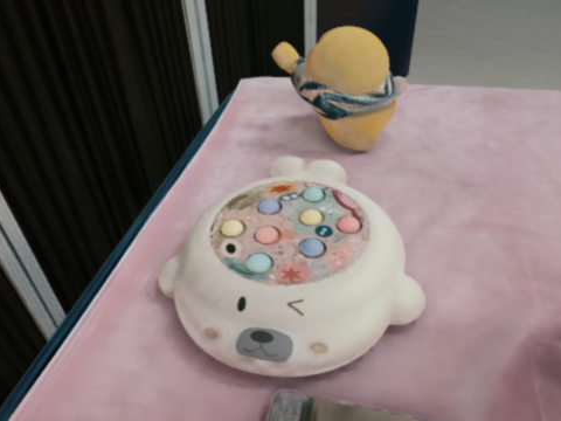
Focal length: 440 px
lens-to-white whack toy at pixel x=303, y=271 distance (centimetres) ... 35.5
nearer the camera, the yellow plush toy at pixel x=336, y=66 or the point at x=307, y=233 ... point at x=307, y=233
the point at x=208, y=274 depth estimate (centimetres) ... 36.6
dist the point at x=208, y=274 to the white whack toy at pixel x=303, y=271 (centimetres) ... 7.8
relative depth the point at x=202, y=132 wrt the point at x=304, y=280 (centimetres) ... 31.1
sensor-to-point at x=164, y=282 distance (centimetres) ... 39.5
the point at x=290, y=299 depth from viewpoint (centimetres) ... 33.7
